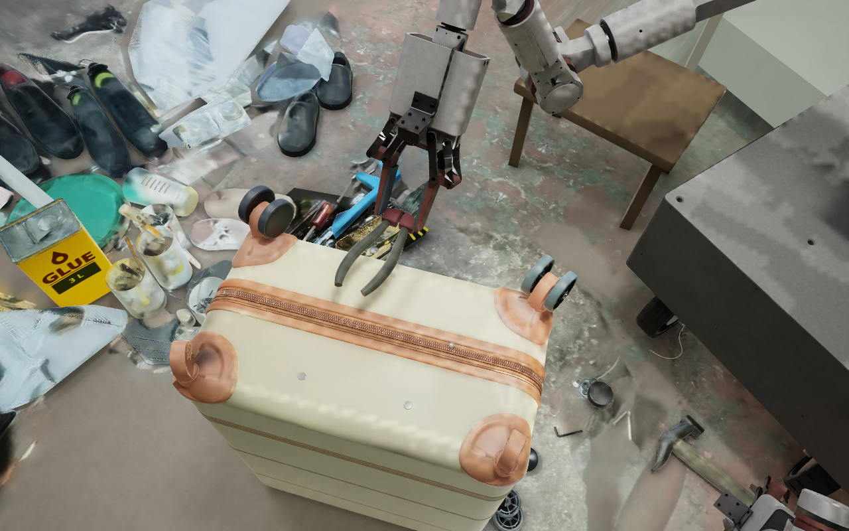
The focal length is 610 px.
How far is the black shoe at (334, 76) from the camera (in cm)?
164.8
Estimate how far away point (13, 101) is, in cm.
145.4
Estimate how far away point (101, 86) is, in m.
1.52
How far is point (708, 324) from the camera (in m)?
0.99
